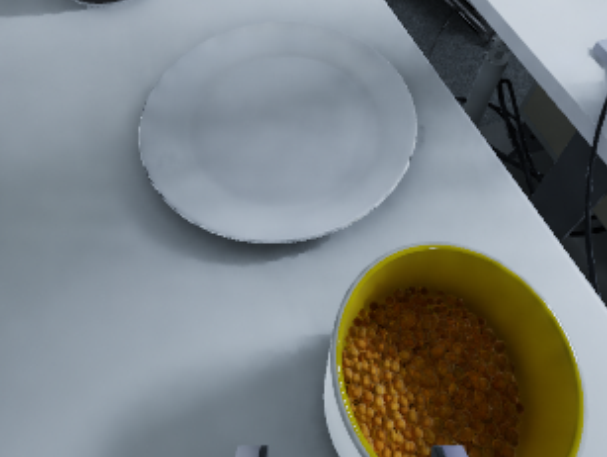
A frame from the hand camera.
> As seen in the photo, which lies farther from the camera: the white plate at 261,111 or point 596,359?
white plate at 261,111
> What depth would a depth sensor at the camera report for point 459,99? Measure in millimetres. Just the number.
1021
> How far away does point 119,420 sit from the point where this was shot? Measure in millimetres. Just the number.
253
